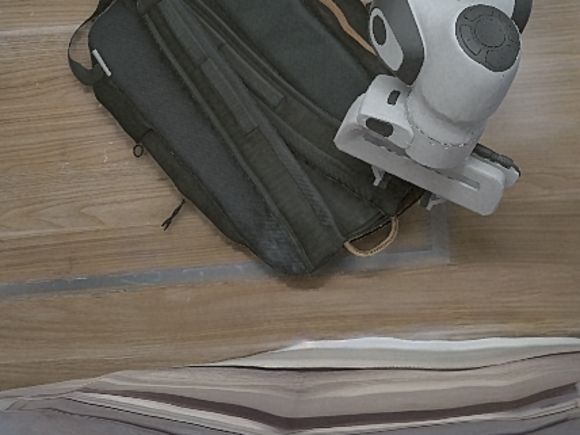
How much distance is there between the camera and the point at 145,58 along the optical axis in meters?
1.39

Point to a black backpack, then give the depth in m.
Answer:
(278,86), 1.355 m

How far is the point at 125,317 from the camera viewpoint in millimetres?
1413

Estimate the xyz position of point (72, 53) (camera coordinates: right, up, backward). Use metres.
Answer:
(-0.297, 0.224, -1.452)

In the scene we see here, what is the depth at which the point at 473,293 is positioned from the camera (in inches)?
53.81

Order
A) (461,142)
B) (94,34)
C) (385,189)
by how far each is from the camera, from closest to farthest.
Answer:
(461,142) → (385,189) → (94,34)

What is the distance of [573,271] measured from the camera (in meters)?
1.36

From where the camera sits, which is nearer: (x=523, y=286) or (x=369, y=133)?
(x=369, y=133)

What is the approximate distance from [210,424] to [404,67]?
1.384 feet

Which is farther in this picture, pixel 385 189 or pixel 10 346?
pixel 10 346

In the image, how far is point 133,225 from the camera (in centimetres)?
142.2

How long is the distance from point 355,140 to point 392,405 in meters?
0.30

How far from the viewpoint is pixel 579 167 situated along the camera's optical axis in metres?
1.37

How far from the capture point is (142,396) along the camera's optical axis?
1159 millimetres

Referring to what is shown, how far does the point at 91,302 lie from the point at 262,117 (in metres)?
0.34

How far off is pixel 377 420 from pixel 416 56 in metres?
0.39

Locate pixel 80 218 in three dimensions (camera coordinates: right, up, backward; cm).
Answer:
(-28.1, -0.2, -143.1)

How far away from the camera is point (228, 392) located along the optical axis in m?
1.22
